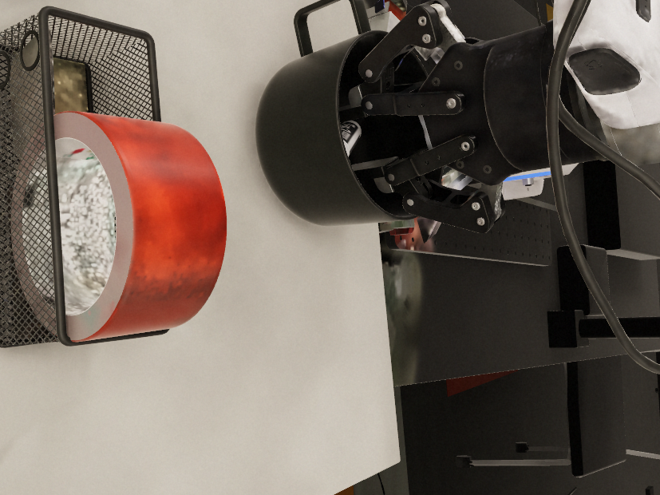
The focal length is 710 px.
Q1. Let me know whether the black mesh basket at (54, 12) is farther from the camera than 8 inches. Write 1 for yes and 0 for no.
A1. 1

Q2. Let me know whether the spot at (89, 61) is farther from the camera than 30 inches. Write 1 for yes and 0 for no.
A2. 0

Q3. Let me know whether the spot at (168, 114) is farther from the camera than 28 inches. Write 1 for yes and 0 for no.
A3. 0

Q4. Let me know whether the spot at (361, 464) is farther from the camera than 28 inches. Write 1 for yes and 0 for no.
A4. 0

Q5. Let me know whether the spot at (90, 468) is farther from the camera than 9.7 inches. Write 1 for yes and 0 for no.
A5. 1

